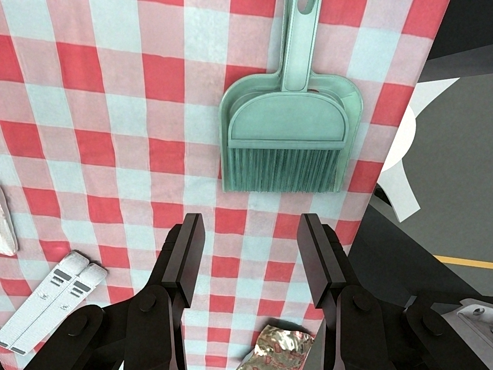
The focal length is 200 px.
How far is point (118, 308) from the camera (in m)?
0.067
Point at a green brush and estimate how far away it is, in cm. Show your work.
Location: (278, 114)
Endpoints: (287, 27), (287, 192)
Size in the image = 192 - 27 = 165 px
Actual size ≈ 15.5 cm
Distance from the camera = focal length * actual size / size in the image = 200 * 15.5 / 165 = 18.8 cm
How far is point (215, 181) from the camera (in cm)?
23.9
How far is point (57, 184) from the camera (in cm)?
24.1
